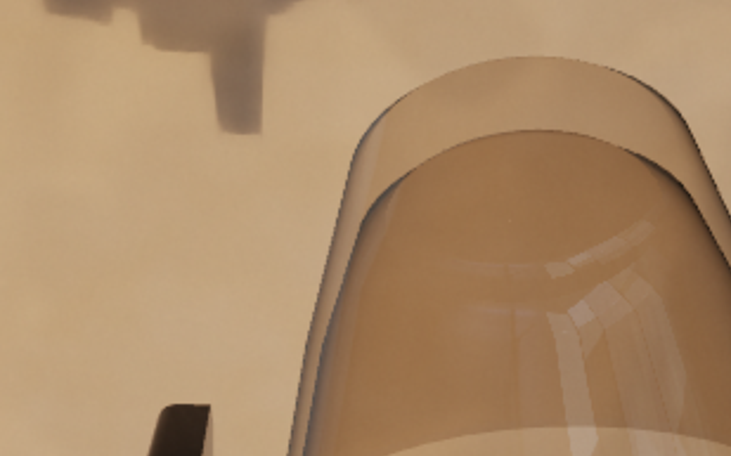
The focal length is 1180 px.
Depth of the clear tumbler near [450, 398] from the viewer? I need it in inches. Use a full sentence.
The camera sees the clear tumbler near [450, 398] at a depth of 5.5 inches.
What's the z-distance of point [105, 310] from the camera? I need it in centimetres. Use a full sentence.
From where the picture was taken, point [105, 310] is about 24.8 centimetres away.
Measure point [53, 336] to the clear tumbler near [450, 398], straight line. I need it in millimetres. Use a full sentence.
The distance of point [53, 336] from the clear tumbler near [450, 398] is about 139 millimetres.
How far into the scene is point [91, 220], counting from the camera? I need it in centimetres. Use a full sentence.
The z-distance from the camera to point [91, 220] is 22.5 centimetres.
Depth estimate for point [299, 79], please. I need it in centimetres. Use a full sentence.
Point [299, 79] is at a depth of 19.6 centimetres.
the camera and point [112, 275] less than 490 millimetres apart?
yep
